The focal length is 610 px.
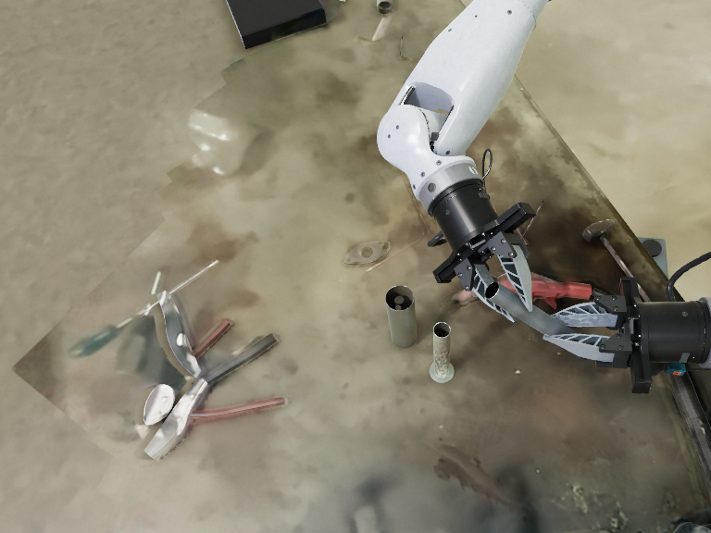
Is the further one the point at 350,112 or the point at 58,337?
the point at 350,112

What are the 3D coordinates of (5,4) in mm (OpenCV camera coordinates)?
(-908, -680, 1575)

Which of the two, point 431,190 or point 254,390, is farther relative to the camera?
point 254,390

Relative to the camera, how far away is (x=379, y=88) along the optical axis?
1.255 meters

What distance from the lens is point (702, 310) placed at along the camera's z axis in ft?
2.105

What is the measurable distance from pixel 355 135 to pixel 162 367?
0.566 m

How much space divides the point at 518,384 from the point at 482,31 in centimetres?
49.7

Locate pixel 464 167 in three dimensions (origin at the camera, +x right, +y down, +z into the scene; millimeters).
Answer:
(127, -116, 710)

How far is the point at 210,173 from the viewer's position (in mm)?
1189

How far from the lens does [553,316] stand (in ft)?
2.305

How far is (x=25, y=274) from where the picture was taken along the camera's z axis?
1.116 metres

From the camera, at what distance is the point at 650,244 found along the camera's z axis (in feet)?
5.835

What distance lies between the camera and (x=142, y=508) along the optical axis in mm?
874

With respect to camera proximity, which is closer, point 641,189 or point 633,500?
point 633,500

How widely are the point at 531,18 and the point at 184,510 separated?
2.634 feet

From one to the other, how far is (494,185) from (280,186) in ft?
1.300

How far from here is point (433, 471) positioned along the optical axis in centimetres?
85.2
